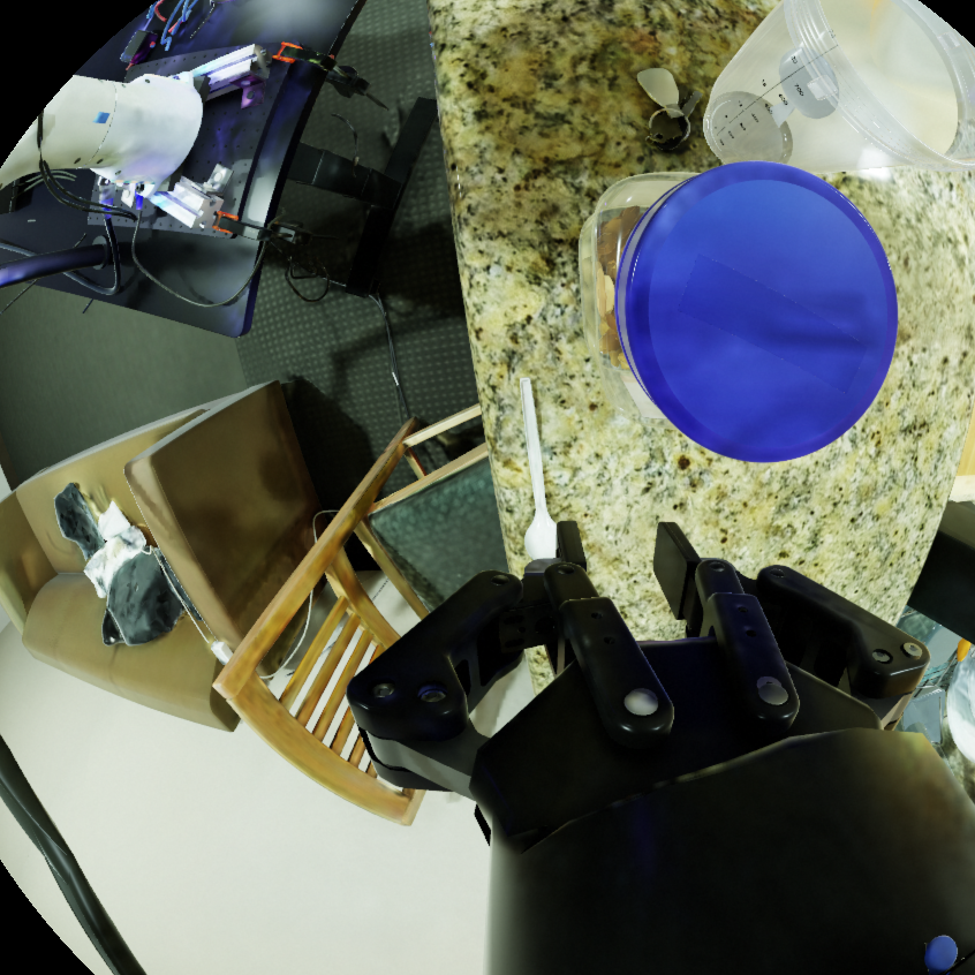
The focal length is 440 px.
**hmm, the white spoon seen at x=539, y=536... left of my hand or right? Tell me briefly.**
My answer: left.

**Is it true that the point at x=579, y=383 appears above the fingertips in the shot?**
Yes.

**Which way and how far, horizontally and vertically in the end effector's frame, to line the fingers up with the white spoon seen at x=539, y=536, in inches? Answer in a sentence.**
To line the gripper up with the white spoon seen at x=539, y=536 in its own frame, it should move 1.2 inches left and 3.0 inches down.

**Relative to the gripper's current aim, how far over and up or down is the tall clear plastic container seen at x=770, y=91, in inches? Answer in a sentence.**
Move the gripper 2.7 inches right and 8.0 inches up.

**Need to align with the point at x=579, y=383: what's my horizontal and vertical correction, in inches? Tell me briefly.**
0.0 inches left and 2.0 inches up, then it's aligned.

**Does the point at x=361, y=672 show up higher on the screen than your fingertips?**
No.

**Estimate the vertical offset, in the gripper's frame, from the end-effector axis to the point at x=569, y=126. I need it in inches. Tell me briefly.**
9.4 inches up.

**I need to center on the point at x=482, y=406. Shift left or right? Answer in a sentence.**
I'm going with left.

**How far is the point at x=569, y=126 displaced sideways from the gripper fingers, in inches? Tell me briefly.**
Roughly 0.4 inches left.

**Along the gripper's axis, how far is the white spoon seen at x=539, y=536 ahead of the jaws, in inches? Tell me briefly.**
7.3 inches or so.

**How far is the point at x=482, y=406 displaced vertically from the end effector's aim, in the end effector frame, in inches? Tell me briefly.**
1.3 inches up in the tool frame.

